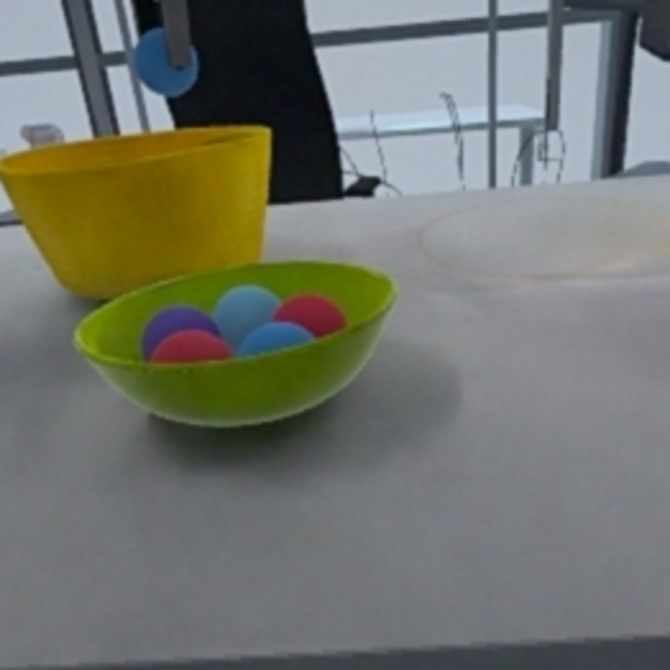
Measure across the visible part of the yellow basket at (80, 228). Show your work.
True size ≈ 17.5 cm
Edges: (25, 228), (268, 198)
Apparent size = √((268 - 25)² + (228 - 198)²) = 245 px
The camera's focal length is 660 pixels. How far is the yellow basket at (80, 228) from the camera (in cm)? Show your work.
Distance = focal length · true size / apparent size = 660 · 17.5 / 245 = 47.1 cm
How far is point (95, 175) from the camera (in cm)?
42.5
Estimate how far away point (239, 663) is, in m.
0.182
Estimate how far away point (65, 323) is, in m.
0.459
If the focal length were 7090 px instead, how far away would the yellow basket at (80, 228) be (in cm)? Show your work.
Distance = focal length · true size / apparent size = 7090 · 17.5 / 245 = 506.4 cm
